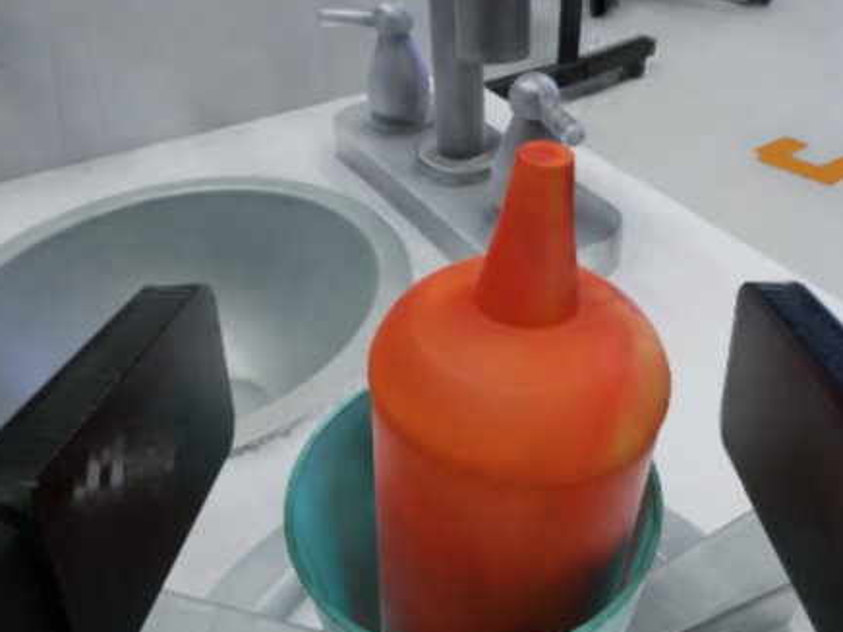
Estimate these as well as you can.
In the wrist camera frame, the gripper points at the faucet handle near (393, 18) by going up.
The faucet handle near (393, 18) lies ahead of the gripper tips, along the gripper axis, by 25 cm.
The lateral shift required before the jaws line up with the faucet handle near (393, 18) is 4 cm left.
